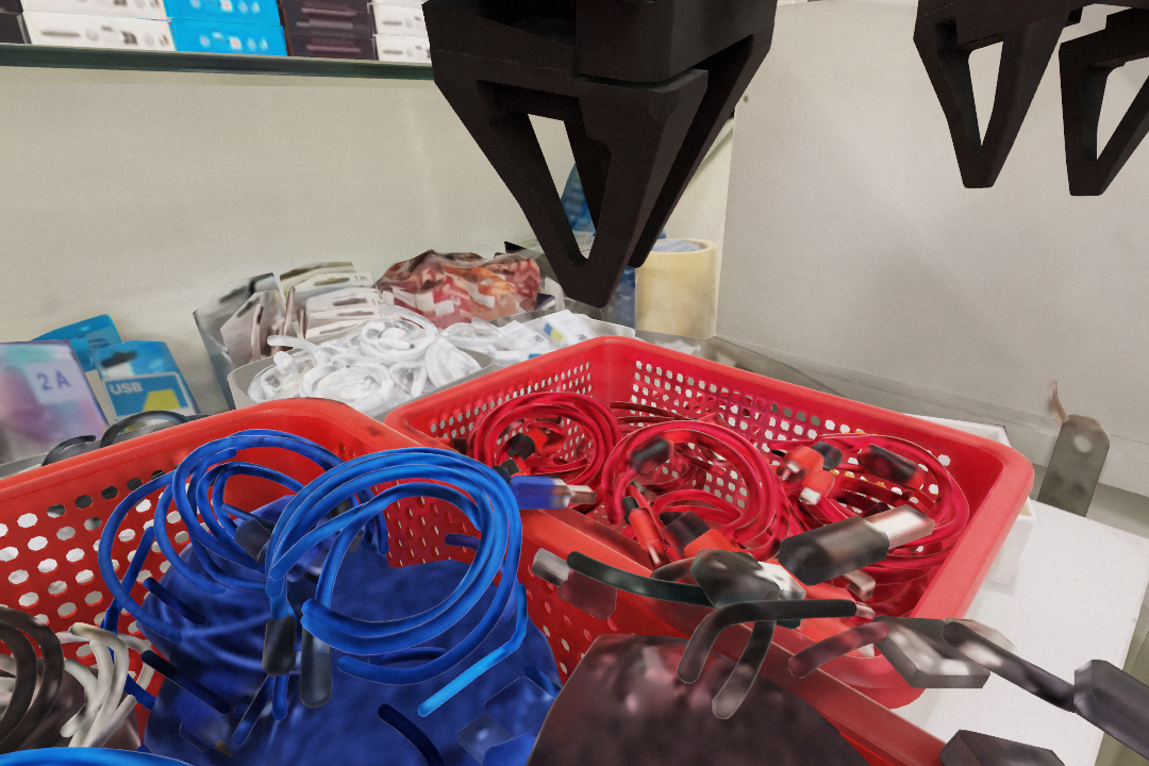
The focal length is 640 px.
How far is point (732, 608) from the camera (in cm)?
11.7
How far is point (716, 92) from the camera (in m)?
0.175
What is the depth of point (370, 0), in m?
0.419
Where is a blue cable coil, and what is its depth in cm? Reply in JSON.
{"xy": [315, 666], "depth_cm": 13.6}
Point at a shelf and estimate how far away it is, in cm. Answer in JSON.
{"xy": [83, 65], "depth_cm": 27.3}
